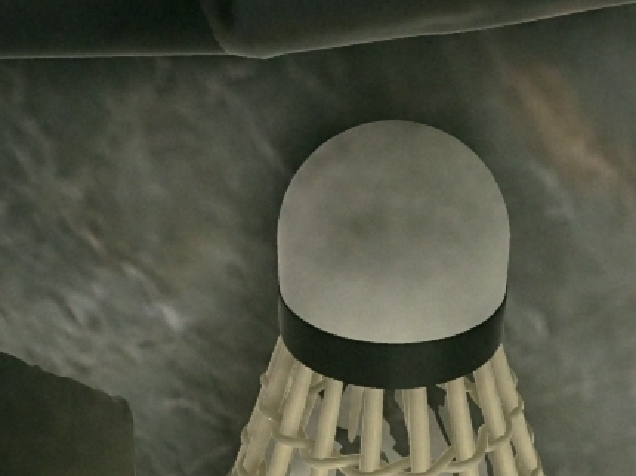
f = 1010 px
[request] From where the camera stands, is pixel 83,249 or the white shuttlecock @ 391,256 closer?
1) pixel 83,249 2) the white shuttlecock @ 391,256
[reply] 2)
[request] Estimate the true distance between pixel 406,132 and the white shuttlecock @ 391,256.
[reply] 0.015 m
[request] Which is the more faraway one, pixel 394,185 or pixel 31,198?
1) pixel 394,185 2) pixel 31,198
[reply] 2)
